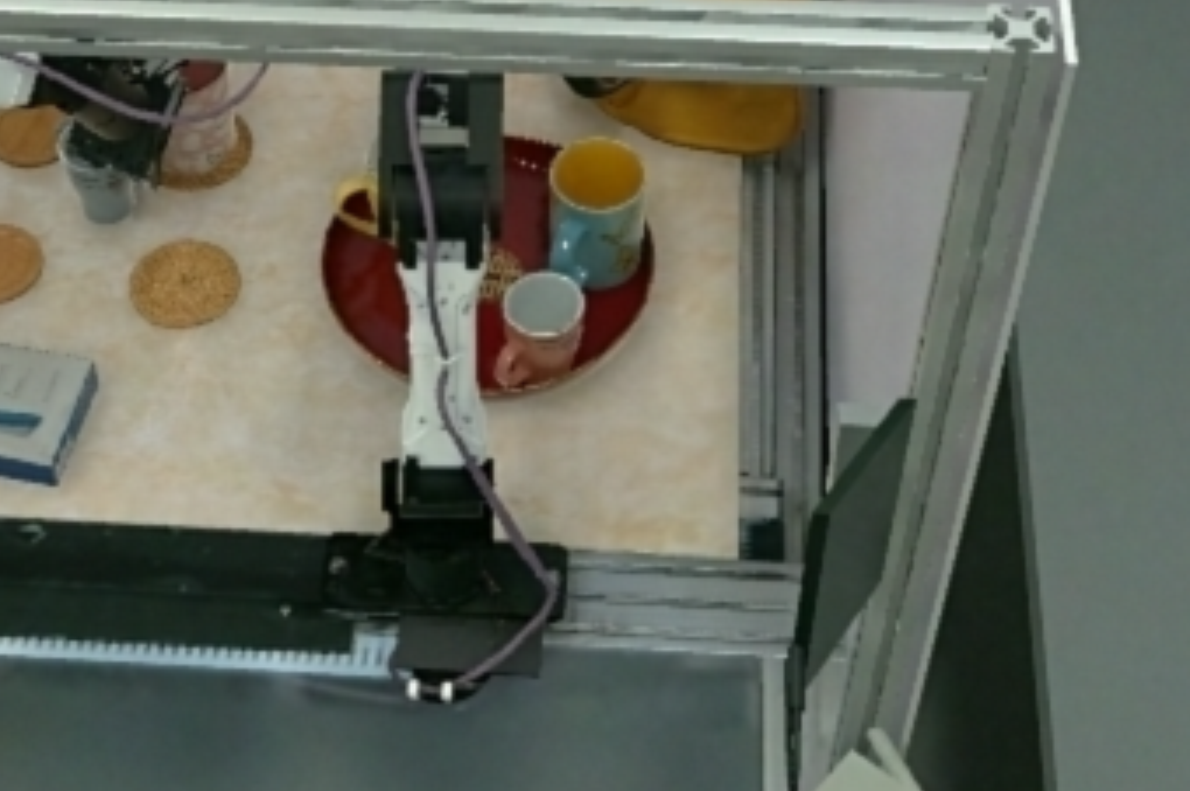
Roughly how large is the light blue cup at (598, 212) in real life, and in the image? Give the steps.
True size ≈ 13.8 cm
Endpoints: (598, 137), (598, 290)
Size in pixels = 290 − 137 = 153 px
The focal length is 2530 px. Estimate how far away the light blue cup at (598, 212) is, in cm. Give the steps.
Depth = focal length × true size / size in pixels = 2530 × 13.8 / 153 = 228.2 cm
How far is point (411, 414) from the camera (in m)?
1.942
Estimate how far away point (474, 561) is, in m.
2.020
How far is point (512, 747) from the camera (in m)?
1.989
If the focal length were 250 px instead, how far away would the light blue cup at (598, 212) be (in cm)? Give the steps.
Depth = focal length × true size / size in pixels = 250 × 13.8 / 153 = 22.5 cm
